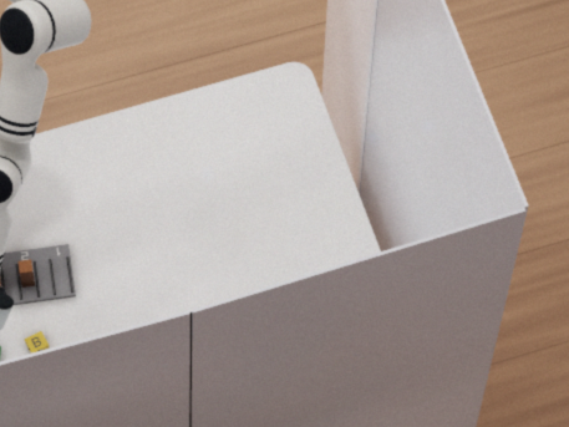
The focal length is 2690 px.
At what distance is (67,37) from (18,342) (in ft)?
1.822

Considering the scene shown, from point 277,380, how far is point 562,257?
1437 millimetres

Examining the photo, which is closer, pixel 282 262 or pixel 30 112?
pixel 30 112

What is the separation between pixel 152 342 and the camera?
2.944 metres

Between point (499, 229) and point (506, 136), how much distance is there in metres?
1.653

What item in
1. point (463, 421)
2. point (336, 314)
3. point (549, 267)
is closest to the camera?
point (336, 314)

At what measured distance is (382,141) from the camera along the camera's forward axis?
143.19 inches

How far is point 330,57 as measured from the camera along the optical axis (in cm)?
424.0

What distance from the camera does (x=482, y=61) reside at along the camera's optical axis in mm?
4689

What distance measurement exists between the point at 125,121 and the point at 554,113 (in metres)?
1.100

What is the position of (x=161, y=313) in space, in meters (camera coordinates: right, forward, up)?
(-0.168, 3.665, -0.136)

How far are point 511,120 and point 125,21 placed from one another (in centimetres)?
69.7

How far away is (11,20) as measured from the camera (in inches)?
126.83

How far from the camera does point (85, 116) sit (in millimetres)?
4629

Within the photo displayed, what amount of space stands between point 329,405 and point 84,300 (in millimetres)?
495

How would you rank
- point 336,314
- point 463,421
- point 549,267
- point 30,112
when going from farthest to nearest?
1. point 549,267
2. point 463,421
3. point 30,112
4. point 336,314

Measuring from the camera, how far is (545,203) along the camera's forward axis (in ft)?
14.997

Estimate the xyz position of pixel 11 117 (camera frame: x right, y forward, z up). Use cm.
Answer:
(-33.4, 328.4, 11.7)

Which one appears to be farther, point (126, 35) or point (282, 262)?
point (126, 35)

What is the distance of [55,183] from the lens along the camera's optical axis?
12.295 ft

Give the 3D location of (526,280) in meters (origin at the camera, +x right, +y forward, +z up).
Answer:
(0.405, 4.508, -0.113)

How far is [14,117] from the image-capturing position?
10.774ft
